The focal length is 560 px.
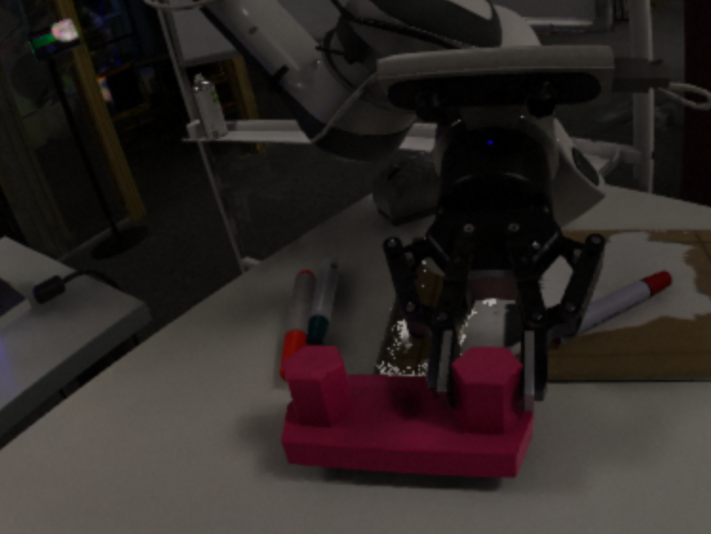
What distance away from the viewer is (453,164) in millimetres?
348

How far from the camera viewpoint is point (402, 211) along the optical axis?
57.3 centimetres

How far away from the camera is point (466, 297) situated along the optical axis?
0.32m

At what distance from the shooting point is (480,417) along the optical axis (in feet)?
0.90

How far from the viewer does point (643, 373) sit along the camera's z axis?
32.5 cm

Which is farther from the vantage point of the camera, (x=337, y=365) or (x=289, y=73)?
(x=289, y=73)

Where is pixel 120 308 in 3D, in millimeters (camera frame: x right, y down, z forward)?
(-232, 36, 525)

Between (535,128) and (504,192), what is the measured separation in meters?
0.06

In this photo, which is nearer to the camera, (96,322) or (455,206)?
(455,206)

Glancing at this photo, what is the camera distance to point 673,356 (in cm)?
33.2

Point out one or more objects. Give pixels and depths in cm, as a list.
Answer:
- pink holder [499,432]: 27.5 cm

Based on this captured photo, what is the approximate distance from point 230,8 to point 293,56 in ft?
0.24

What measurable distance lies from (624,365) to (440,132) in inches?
7.84

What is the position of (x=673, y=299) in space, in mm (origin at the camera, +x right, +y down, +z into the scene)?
(243, 18, 384)

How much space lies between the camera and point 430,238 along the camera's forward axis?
340 mm

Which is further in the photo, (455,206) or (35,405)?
(35,405)

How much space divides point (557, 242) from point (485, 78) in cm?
10.3

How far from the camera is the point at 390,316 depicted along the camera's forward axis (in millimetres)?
439
